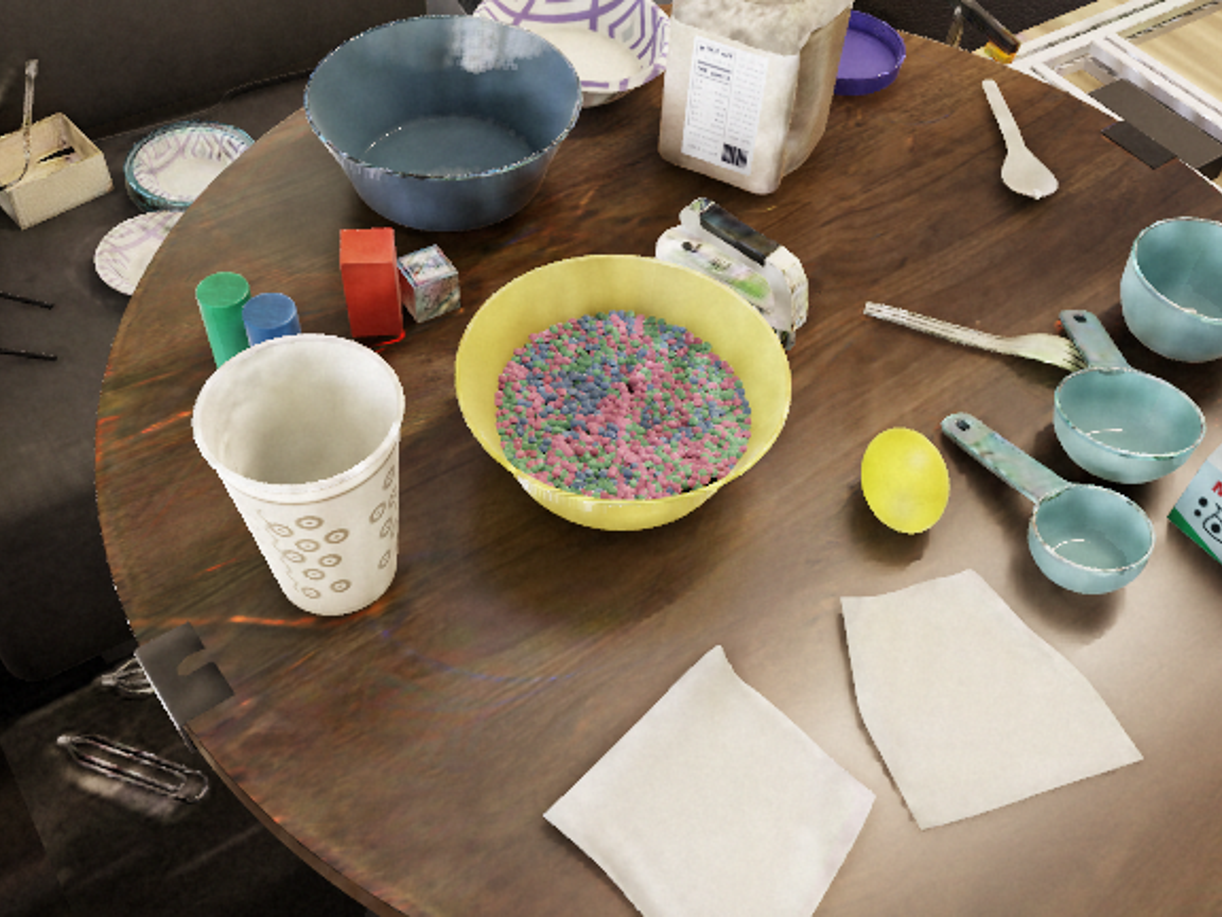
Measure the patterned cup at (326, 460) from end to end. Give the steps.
Real size ~ 13.5 cm
Edges: (256, 343), (394, 574)
Apparent size = sqrt((394 - 256)**2 + (574 - 343)**2) = 269 px
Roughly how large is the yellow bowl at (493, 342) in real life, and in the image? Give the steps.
Real size ~ 16.2 cm
Edges: (522, 276), (723, 486)
Apparent size = sqrt((723 - 522)**2 + (486 - 276)**2) = 291 px
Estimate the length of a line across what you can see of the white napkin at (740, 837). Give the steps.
Real size ~ 11.4 cm
Edges: (631, 728), (814, 911)
Apparent size = sqrt((814 - 631)**2 + (911 - 728)**2) = 259 px
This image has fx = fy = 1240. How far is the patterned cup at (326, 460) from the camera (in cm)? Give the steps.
Distance from the camera = focal length * real size / apparent size = 1240 * 13.5 / 269 = 62.2 cm
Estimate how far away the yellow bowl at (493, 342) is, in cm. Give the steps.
Distance from the camera = focal length * real size / apparent size = 1240 * 16.2 / 291 = 69.0 cm
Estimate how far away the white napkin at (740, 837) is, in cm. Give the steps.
Distance from the camera = focal length * real size / apparent size = 1240 * 11.4 / 259 = 54.6 cm
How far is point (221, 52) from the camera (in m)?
1.89
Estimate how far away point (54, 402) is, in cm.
151.0
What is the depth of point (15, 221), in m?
1.70
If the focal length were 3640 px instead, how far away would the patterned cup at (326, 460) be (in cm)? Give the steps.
Distance from the camera = focal length * real size / apparent size = 3640 * 13.5 / 269 = 182.7 cm
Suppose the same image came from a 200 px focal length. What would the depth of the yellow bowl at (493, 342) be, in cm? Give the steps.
Distance from the camera = focal length * real size / apparent size = 200 * 16.2 / 291 = 11.1 cm
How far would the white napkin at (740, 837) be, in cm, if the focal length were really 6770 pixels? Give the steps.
Distance from the camera = focal length * real size / apparent size = 6770 * 11.4 / 259 = 298.0 cm
